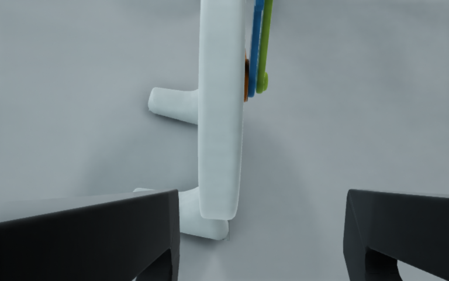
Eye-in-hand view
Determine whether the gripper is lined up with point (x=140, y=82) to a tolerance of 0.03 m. No
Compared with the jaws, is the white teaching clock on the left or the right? Left
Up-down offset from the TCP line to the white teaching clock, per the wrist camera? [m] 0.017 m up
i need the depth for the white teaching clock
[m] 0.118 m
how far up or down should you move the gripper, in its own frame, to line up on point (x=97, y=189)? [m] 0.021 m down
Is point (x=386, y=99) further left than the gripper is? No
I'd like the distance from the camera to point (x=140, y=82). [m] 0.214 m
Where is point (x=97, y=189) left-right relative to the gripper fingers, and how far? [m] 0.052 m to the left
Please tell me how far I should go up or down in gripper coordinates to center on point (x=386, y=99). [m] 0.015 m down
